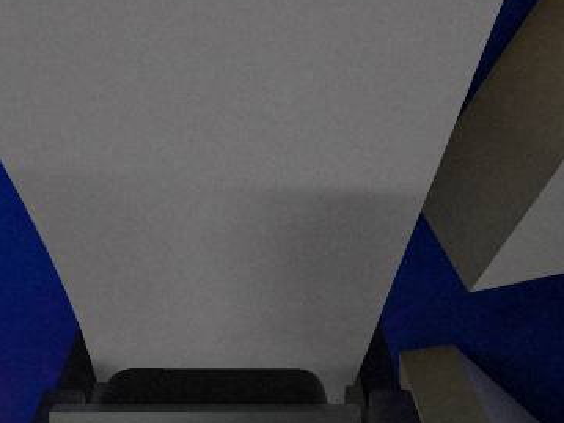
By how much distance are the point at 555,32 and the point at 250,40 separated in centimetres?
25.9

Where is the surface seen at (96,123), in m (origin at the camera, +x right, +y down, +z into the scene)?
(-0.029, -0.014, 0.122)

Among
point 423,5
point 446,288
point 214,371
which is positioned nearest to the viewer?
point 214,371

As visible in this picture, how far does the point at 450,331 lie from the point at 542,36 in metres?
0.169

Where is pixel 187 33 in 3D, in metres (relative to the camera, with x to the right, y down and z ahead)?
(-0.014, -0.026, 0.117)

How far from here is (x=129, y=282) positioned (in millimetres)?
132

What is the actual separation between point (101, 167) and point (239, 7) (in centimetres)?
3.4

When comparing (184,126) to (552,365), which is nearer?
(184,126)

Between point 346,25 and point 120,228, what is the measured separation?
4.9cm

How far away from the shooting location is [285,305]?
0.441ft

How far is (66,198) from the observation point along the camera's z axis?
0.415 ft

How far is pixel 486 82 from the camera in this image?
382mm

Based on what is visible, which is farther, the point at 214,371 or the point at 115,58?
the point at 115,58

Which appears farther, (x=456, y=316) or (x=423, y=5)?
(x=456, y=316)

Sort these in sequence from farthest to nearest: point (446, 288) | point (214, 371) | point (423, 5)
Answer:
point (446, 288) > point (423, 5) > point (214, 371)

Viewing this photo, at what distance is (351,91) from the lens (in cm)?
12.1

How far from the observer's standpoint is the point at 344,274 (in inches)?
5.21

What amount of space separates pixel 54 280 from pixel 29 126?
307 mm

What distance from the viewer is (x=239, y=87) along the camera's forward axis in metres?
0.120

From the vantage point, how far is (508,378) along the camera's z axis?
0.451m

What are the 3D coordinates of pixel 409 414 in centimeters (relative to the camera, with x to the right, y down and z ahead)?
(2.0, 3.3, 12.6)

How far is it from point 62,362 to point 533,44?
0.964 feet

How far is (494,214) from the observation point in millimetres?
314
